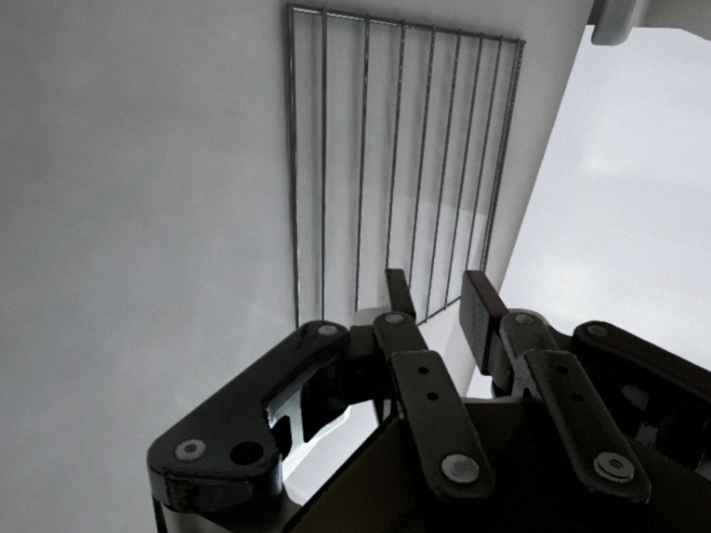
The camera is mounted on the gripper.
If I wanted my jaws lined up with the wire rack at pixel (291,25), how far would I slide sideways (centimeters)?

I'd say 5.1 cm left.

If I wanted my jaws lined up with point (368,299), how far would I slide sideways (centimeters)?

I'd say 2.1 cm left.

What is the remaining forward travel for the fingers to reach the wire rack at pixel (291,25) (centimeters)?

That'd be 5.6 cm.

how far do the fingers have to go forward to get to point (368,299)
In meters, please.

About 0.104 m, forward only.

